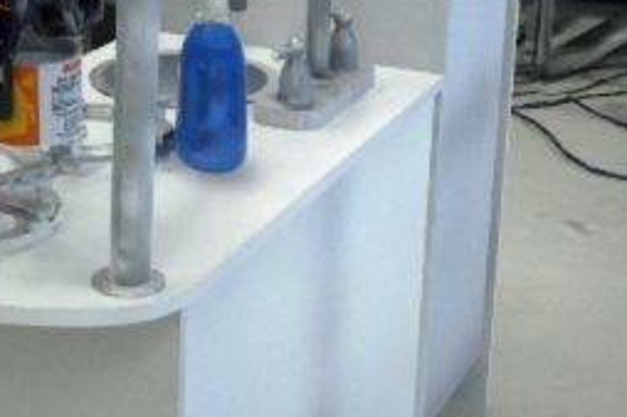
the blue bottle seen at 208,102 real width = 49 mm
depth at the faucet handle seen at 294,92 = 1226 mm
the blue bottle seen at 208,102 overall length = 109 mm
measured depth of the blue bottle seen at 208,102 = 1100 mm
